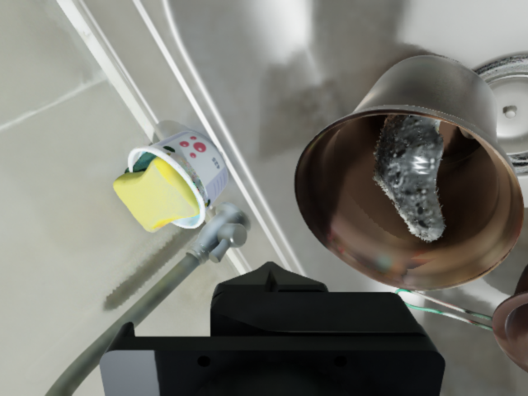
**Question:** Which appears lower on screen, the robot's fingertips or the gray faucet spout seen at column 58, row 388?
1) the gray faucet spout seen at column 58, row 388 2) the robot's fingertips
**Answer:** 1

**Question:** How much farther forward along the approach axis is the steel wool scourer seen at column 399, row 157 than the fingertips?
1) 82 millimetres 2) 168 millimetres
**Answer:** 1

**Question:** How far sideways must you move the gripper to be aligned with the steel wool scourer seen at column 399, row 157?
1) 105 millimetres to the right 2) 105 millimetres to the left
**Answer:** 1

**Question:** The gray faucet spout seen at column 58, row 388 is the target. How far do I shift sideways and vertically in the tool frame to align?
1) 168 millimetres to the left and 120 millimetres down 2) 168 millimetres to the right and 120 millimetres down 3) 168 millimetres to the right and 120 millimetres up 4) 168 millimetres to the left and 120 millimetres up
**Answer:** 1

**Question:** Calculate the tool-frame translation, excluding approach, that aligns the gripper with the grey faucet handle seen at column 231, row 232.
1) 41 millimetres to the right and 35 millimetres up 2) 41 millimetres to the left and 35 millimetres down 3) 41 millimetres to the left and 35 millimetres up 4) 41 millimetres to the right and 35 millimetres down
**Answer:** 2

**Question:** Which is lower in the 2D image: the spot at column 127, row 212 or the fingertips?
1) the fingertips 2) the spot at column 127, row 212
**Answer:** 1

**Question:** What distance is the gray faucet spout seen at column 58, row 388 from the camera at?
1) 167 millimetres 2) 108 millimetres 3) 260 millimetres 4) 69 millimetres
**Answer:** 3

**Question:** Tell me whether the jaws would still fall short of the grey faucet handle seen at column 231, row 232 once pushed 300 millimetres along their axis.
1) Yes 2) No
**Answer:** 2

